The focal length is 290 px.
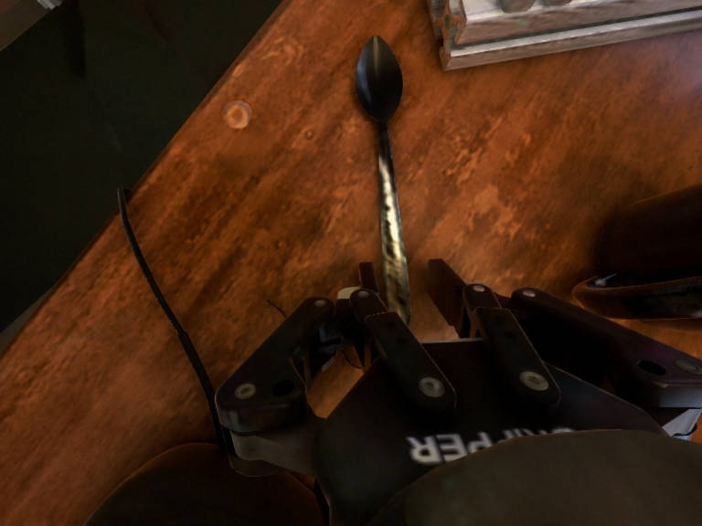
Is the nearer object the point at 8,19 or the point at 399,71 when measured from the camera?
the point at 399,71

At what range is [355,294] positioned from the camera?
0.407ft

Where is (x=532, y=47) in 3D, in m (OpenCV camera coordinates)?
(0.117, -0.140, 0.189)

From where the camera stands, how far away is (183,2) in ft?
3.459

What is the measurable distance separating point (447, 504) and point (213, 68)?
51.96 inches

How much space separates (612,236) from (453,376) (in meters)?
0.166

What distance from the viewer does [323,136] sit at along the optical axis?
19.1 cm

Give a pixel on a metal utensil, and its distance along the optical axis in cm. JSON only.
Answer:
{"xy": [371, 94], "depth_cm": 19.2}

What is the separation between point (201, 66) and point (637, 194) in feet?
4.183

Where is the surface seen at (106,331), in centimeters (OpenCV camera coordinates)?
(-14.6, 4.1, 17.5)

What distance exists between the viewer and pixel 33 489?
6.50 inches

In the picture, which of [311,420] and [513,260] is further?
[513,260]

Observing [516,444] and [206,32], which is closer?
[516,444]

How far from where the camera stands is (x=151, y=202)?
0.183 meters

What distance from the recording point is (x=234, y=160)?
0.615ft

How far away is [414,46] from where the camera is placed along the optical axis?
0.199 meters

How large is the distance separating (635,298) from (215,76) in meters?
1.271

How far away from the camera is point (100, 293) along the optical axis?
0.581 feet
